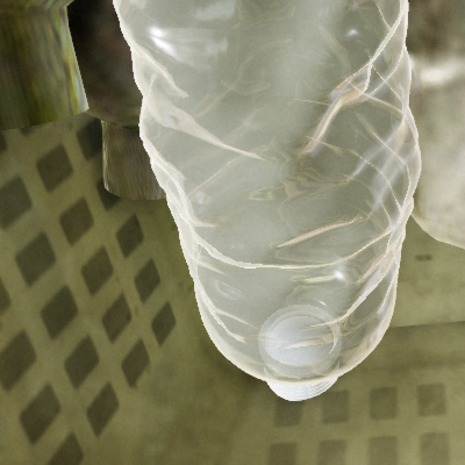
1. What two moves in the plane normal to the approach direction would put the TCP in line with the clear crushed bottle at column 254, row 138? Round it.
Translate 1 in to the left and 1 in up.
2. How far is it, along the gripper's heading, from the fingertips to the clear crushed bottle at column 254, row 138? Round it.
About 3 in.
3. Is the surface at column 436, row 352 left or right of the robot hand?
Right, I think.
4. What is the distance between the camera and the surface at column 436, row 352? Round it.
Looks like 13 in.
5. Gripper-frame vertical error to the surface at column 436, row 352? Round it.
The up/down move of the end effector in its own frame that lines it up with the surface at column 436, row 352 is 3 in down.
